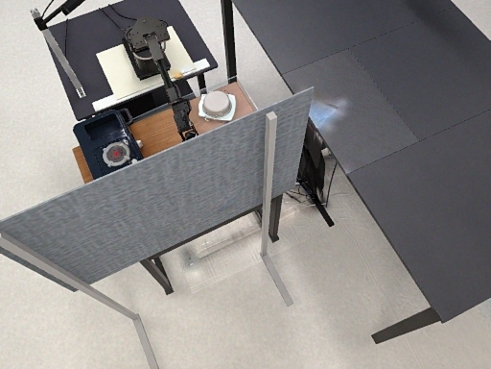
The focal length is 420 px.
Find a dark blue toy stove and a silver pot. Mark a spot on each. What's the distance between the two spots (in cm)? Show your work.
Dark blue toy stove: pixel (110, 135), depth: about 133.6 cm
Silver pot: pixel (215, 107), depth: about 138.0 cm
Gap in the image plane: about 34.3 cm
Depth gap = 138.0 - 133.6 = 4.4 cm
Distance = sqrt(gap in the image plane^2 + depth gap^2) = sqrt(34.3^2 + 4.4^2) = 34.6 cm
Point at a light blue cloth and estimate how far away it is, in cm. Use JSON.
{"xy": [230, 115], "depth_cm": 140.1}
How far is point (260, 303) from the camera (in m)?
1.808
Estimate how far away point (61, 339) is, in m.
1.762
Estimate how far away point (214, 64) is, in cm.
151.9
